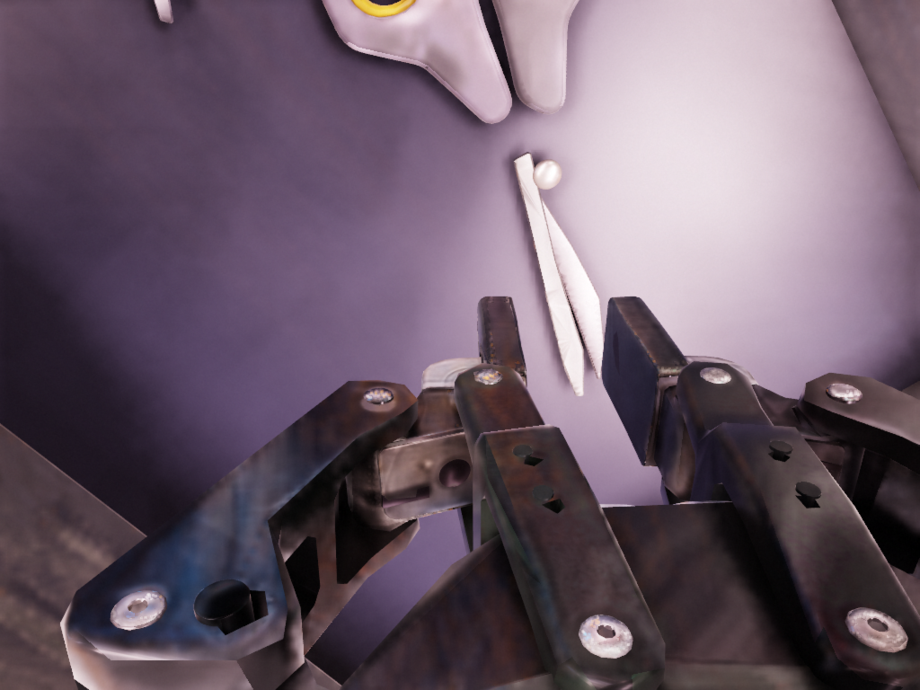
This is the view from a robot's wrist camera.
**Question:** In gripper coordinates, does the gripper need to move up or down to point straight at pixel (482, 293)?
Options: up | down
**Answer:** down

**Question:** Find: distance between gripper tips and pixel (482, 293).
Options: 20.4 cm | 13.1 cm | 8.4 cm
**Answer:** 8.4 cm

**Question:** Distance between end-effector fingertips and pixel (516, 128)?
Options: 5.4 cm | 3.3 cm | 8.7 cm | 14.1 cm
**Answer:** 8.7 cm

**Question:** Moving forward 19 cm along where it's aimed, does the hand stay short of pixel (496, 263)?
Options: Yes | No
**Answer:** No

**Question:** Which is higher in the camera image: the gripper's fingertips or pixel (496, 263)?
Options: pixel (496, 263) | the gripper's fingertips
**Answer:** pixel (496, 263)

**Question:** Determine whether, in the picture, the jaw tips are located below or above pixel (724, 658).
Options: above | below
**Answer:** above

